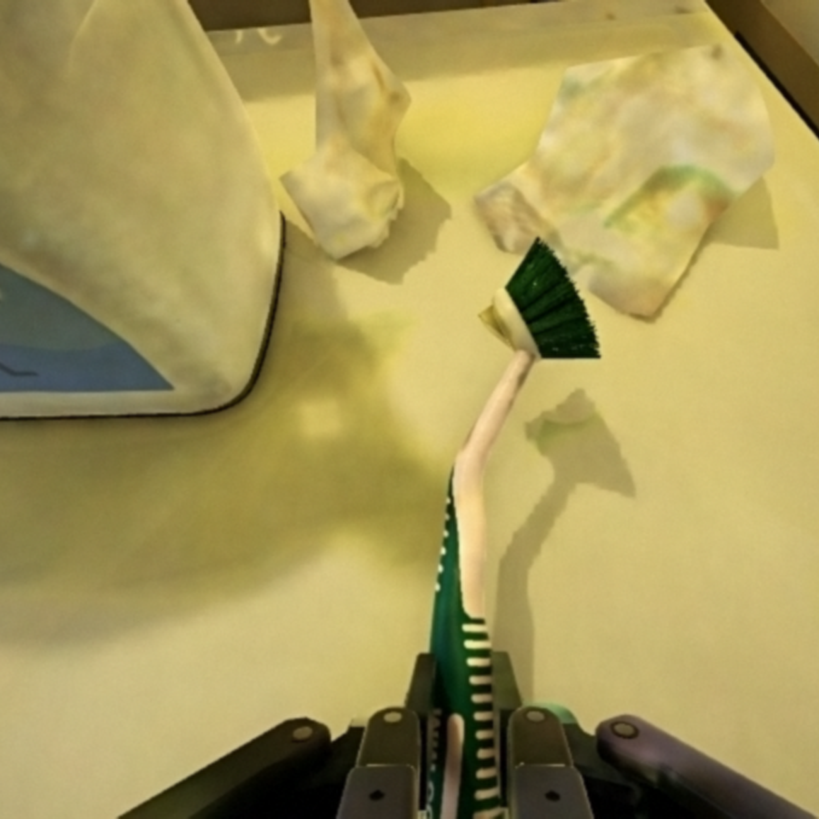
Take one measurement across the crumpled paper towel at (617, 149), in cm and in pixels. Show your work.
Physical span ≈ 14.0 cm
Opposite edges: (555, 99), (709, 223)
Span in pixels = √((709 - 555)² + (223 - 99)²) = 198 px
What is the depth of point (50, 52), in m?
0.128
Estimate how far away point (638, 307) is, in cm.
27.1
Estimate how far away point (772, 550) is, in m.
0.215
